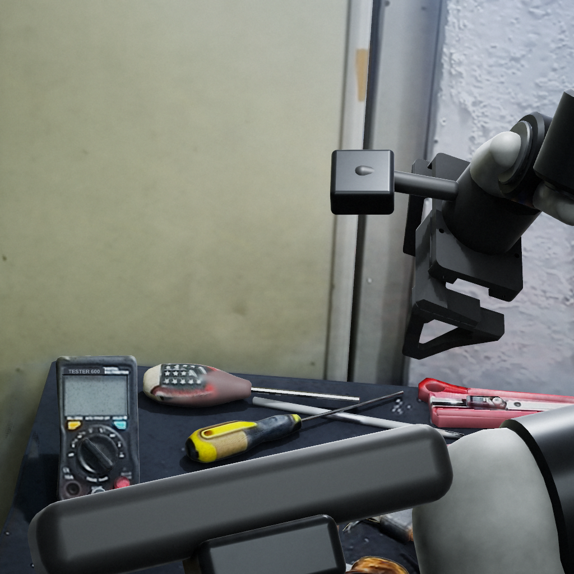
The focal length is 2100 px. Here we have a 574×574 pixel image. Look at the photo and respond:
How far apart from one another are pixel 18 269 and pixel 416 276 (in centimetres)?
43.0

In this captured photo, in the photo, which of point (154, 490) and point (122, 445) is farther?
point (122, 445)

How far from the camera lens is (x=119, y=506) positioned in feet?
2.764

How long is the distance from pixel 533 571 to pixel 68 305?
84.7 cm

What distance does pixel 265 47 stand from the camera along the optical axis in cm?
157.3

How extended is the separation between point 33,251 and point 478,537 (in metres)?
0.826

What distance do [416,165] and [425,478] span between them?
0.610 metres

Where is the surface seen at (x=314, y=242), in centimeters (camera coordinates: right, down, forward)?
(2.2, -3.6, 167.3)

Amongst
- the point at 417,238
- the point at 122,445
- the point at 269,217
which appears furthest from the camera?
the point at 269,217

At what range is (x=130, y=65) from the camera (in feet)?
5.209

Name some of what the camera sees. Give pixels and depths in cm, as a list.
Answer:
- yellow black screwdriver (212, 447): 161.9 cm
- white rod (356, 418): 167.9 cm

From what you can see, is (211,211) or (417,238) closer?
(417,238)

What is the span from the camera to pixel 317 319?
5.635ft

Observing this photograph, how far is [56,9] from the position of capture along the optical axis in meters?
1.563

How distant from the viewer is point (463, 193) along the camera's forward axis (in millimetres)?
1382

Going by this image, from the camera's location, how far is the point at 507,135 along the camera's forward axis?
4.298ft

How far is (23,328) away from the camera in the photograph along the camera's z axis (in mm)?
1737

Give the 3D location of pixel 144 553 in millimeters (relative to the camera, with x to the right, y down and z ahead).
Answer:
(-57, 107, 843)
